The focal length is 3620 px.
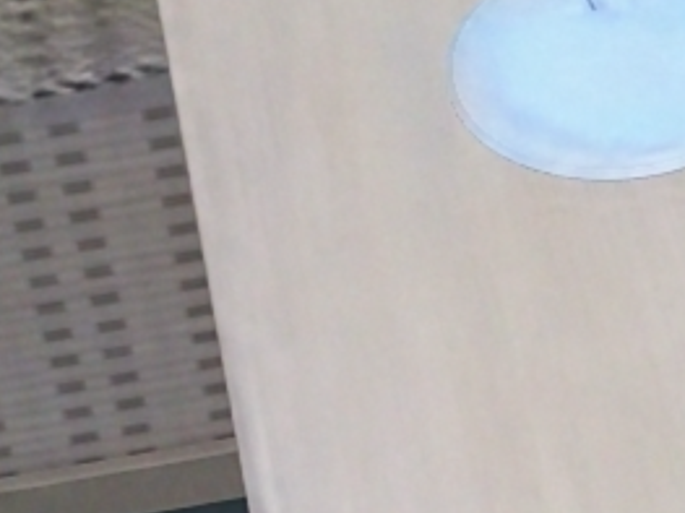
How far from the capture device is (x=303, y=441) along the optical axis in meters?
0.741

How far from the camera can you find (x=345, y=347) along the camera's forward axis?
2.487ft

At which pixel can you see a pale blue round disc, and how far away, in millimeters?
(600, 66), 807 millimeters

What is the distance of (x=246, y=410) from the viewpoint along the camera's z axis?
74.9cm

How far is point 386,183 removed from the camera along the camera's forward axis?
0.792 m

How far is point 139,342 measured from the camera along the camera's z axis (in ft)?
5.274

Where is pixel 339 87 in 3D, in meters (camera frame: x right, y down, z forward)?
(-0.001, -0.038, 0.817)

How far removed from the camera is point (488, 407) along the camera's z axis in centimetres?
74.1

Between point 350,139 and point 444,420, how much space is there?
3.52 inches

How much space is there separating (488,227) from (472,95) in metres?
0.041

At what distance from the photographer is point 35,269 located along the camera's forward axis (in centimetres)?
156.9

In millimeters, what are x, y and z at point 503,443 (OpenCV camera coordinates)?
(33, 38, 733)

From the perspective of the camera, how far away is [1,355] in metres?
1.603

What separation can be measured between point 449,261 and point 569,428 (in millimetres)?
56

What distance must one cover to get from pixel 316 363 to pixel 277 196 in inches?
2.06
